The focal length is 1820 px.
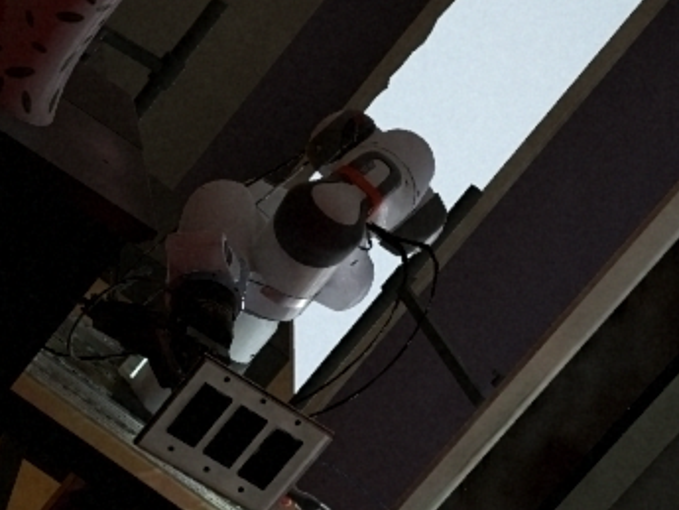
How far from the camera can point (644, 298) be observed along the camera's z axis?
1.848m

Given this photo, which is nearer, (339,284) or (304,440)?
(304,440)

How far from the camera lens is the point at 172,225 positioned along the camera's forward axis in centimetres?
349.7

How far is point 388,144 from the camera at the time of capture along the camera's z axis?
2301 millimetres

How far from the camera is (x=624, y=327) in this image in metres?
1.848

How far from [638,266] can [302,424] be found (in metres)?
0.384

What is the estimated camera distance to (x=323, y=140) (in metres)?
2.416

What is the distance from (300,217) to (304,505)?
97.8cm

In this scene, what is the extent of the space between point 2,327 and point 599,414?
0.599 metres

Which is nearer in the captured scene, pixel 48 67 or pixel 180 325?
pixel 48 67

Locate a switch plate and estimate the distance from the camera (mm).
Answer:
[205, 412], 1856 mm

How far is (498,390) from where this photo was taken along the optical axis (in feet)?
6.270

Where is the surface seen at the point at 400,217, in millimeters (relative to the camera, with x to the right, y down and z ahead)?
(76, -47, 2282)

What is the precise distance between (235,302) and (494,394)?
303 millimetres

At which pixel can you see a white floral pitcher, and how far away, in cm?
(6, 38), 176.7 cm

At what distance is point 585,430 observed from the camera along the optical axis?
180.6 centimetres

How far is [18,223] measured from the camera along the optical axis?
1780 millimetres

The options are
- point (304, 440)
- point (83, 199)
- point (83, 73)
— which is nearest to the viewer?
point (83, 199)

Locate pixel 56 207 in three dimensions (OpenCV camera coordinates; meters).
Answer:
(-0.277, -0.046, 1.780)
